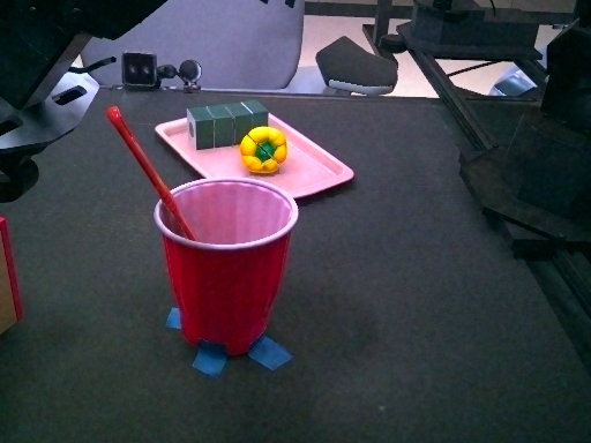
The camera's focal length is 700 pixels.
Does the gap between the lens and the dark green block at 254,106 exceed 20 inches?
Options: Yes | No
Yes
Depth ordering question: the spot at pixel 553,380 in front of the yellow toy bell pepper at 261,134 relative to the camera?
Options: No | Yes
Yes
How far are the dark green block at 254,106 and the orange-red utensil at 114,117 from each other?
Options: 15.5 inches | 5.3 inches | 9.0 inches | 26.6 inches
15.5 inches
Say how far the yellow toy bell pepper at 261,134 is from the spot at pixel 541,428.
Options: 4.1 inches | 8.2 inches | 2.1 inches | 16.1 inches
16.1 inches
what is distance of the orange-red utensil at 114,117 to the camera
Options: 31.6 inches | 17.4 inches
17.4 inches
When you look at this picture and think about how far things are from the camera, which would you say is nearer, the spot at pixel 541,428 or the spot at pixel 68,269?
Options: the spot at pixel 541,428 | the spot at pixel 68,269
the spot at pixel 541,428
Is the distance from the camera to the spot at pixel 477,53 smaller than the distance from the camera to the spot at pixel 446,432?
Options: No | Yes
No
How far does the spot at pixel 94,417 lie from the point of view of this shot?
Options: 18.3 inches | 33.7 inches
18.3 inches
